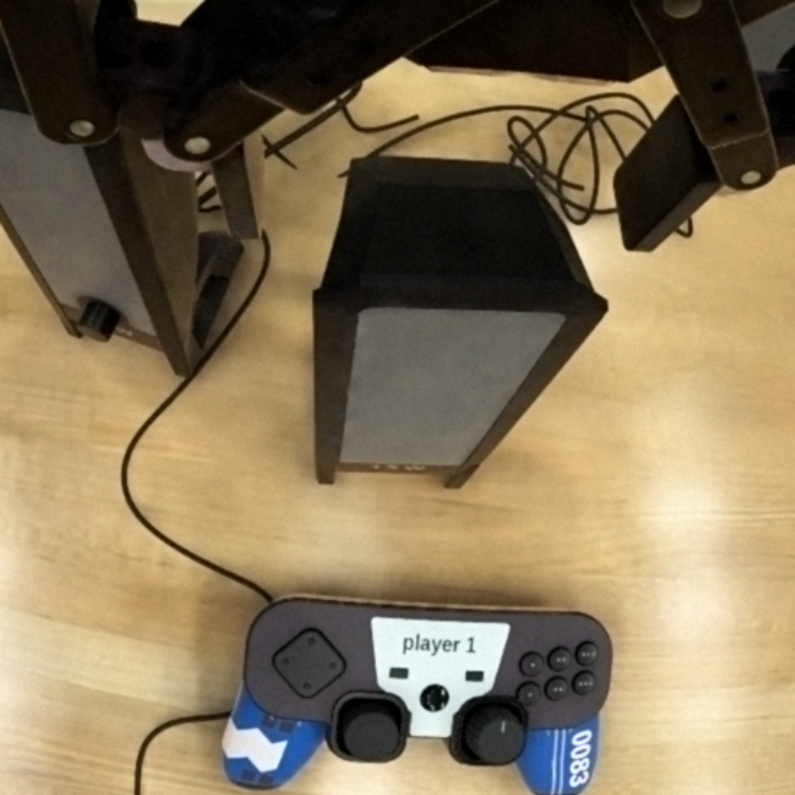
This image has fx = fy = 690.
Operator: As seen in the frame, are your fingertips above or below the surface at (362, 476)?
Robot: Above
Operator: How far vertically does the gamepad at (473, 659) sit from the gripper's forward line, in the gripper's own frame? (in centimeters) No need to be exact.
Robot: 12cm down
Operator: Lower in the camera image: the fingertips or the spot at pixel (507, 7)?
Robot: The fingertips
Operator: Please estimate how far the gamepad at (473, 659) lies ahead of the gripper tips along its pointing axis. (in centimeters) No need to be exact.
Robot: 10cm
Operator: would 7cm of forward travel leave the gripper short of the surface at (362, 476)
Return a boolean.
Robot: True
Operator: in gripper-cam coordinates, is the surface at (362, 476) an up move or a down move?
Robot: Down
